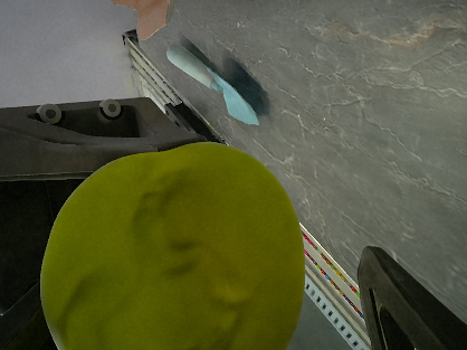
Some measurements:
In the gripper's forward direction, the gap from the tips to the light blue trowel @ [231, 98] measures 29.7 centimetres.
From the hand's current position, the point at [253, 3] is to the right.
Lining my fingers up with the light blue trowel @ [231, 98] takes a sideways move of 0.9 centimetres to the right.
